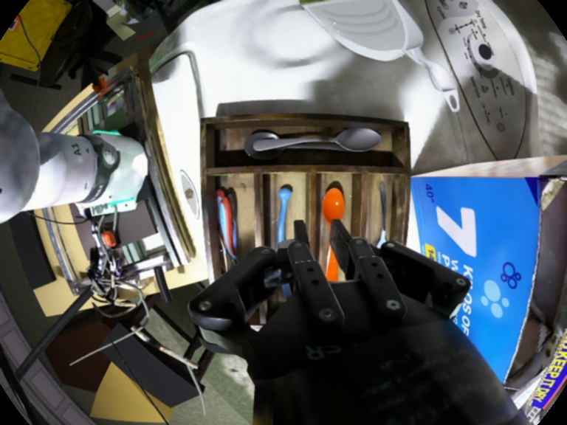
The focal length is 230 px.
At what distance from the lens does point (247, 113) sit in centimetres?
31.7

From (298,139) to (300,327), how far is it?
26.3 cm

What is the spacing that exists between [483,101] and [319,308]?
17.84 inches

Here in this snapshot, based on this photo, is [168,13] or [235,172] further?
[168,13]

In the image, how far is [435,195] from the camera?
0.27m

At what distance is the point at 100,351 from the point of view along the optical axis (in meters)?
1.06

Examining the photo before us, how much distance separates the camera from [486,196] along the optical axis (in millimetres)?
170

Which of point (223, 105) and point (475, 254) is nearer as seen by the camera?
point (475, 254)

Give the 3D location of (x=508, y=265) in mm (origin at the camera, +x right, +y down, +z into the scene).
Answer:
(232, 54, 149)

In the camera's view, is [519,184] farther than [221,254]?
No

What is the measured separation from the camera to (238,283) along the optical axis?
96 mm

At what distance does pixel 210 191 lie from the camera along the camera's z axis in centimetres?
30.0

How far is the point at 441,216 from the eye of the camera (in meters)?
0.27

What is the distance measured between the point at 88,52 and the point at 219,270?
6.206ft

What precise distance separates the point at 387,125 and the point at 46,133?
48.1 centimetres

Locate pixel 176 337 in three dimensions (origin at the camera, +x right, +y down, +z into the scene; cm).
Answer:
(-81.1, 94.4, 141.3)

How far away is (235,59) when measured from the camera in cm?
30.3
